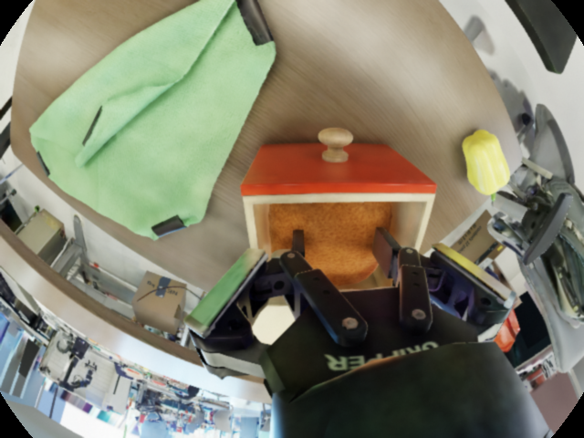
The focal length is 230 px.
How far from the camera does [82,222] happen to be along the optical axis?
3.782 ft

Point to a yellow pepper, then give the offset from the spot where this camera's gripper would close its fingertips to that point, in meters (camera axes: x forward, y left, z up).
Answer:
[484, 171], offset (-0.006, -0.145, 0.058)

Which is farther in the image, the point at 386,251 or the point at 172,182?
the point at 172,182

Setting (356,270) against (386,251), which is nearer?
(386,251)

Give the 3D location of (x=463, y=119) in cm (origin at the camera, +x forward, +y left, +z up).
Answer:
(17.2, -16.7, 9.8)

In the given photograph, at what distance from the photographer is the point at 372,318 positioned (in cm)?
7.8

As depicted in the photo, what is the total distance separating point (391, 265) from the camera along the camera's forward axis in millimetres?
131

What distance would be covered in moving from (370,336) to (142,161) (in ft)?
0.79

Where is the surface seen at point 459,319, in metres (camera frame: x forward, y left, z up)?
(0.070, -0.067, -0.040)

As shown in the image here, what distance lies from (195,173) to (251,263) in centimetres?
14.2

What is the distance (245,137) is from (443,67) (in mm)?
192

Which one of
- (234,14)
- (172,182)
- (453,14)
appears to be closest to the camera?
(234,14)

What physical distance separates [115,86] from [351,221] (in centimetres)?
24.2

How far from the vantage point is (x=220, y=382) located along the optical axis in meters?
0.24

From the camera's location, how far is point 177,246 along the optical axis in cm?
27.2

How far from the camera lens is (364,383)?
35 millimetres

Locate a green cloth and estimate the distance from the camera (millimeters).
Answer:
(171,91), 163 millimeters

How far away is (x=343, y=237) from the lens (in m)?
0.16

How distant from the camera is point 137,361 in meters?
0.24
